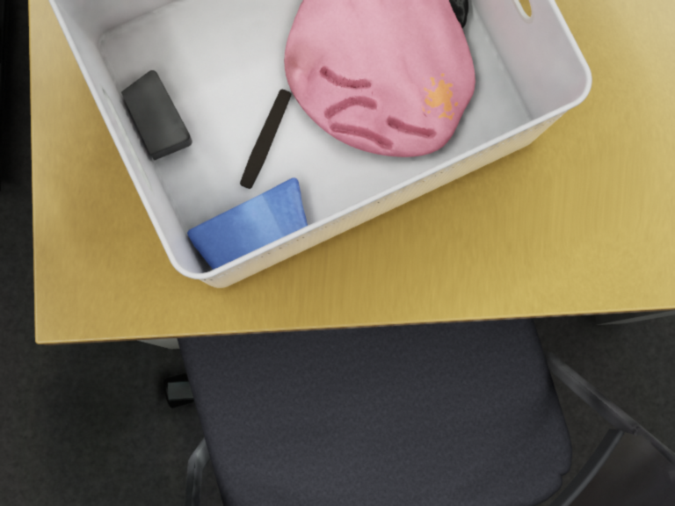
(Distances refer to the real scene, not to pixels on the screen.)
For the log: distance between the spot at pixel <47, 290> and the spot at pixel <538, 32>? approx. 51.0 centimeters
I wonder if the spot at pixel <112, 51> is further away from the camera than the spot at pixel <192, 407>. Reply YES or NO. NO
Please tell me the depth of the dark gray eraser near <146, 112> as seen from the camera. approx. 93.5 centimeters
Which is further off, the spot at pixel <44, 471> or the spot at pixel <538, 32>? the spot at pixel <44, 471>
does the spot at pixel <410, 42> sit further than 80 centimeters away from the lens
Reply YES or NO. YES
